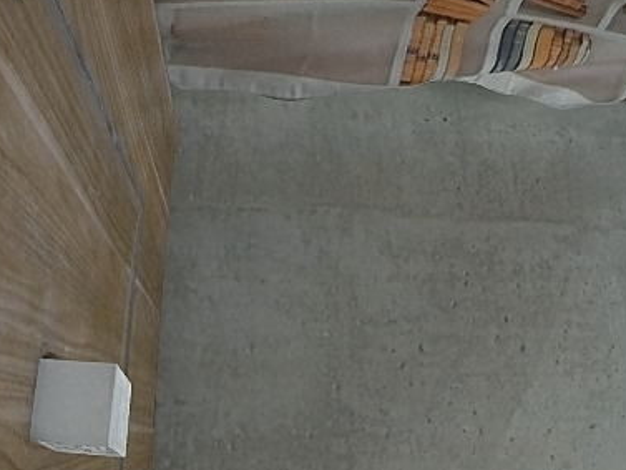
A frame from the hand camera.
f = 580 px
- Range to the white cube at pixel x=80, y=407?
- 32.2 cm.
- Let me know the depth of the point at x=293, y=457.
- 80.7 cm.
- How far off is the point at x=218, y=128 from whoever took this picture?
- 98.3 cm.
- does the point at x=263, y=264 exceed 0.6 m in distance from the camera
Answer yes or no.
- Yes.
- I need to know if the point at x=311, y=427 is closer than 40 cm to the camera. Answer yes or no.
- No.
